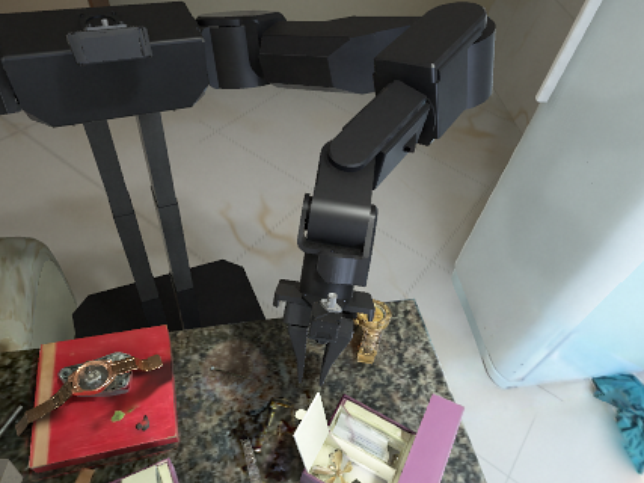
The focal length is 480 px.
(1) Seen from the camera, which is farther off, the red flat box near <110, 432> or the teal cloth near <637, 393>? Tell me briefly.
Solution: The teal cloth, by depth.
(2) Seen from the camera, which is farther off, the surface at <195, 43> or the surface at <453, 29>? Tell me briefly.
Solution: The surface at <195, 43>, by depth.
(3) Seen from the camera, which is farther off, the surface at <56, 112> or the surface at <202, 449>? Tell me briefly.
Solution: The surface at <56, 112>, by depth.
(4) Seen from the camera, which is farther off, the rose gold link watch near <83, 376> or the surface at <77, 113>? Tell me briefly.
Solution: The surface at <77, 113>, by depth.
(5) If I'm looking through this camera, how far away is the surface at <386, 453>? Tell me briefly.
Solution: Maybe 603mm.
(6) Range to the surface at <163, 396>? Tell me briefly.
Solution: That's 609mm.
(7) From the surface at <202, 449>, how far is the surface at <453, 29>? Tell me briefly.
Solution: Just about 593mm.
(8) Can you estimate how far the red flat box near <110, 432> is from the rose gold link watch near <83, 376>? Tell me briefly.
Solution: That's roughly 76mm.
